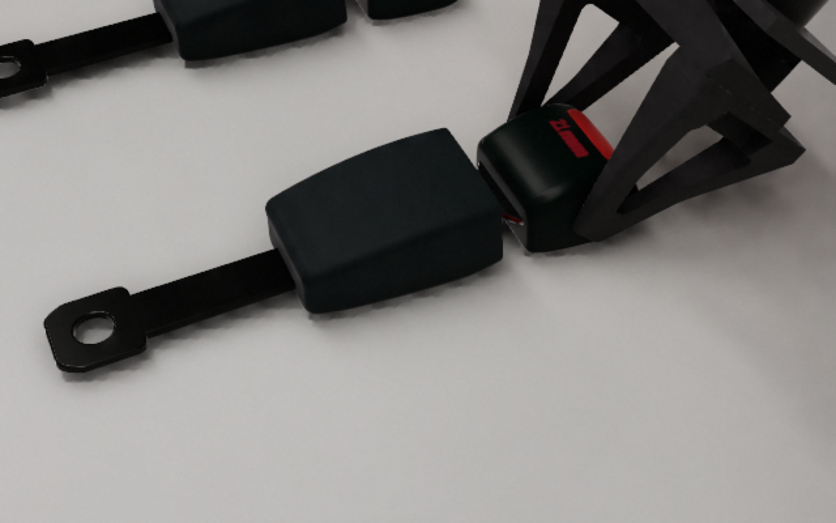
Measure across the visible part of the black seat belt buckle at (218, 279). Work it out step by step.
True size ≈ 15.7 cm
Edges: (47, 337), (489, 189)
Apparent size = √((489 - 47)² + (337 - 189)²) = 466 px
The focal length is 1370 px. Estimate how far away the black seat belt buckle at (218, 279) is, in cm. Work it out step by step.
Distance = focal length · true size / apparent size = 1370 · 15.7 / 466 = 46.2 cm
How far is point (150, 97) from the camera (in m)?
0.558
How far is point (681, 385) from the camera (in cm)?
45.6
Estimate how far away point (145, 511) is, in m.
0.419
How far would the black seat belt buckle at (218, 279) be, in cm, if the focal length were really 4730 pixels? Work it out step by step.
Distance = focal length · true size / apparent size = 4730 · 15.7 / 466 = 159.4 cm
